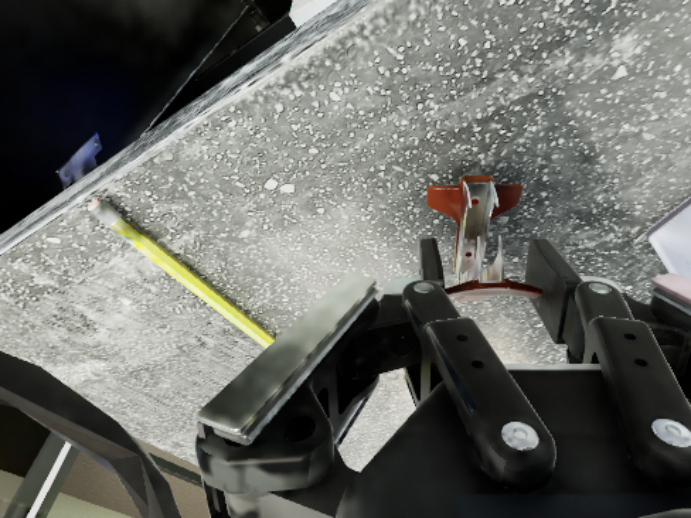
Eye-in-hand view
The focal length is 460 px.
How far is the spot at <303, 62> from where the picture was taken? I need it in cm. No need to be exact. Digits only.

16

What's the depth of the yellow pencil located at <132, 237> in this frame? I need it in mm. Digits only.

225

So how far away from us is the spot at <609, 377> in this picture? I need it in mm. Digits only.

89

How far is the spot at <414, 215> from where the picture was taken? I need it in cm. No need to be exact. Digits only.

21

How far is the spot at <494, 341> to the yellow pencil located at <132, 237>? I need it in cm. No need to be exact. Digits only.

20

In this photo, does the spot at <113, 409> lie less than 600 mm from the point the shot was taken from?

yes

